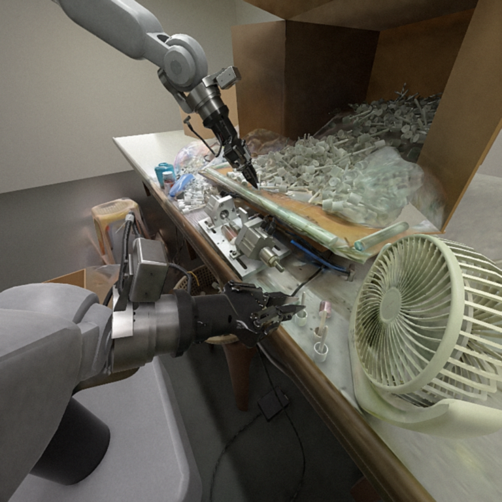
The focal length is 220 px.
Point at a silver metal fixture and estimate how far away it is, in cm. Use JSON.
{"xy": [244, 235], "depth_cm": 47.6}
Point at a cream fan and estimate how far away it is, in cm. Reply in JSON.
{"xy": [389, 341], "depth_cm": 22.2}
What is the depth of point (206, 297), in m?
0.26
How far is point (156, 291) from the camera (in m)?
0.18
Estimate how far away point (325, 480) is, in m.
0.70
